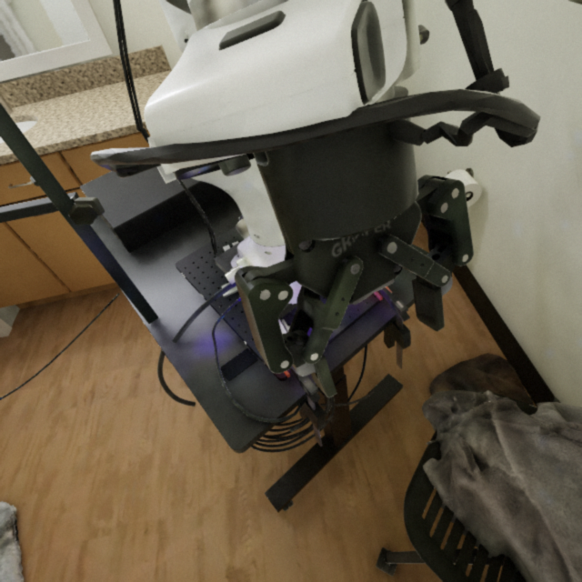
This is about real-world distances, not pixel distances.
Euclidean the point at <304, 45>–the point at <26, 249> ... 2036 millimetres.
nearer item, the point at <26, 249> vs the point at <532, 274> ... The point at <532, 274>.
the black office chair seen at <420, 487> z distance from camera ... 763 millimetres.
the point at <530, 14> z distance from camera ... 939 millimetres.
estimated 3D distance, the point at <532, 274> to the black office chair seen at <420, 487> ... 792 millimetres.
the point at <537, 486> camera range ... 614 millimetres.
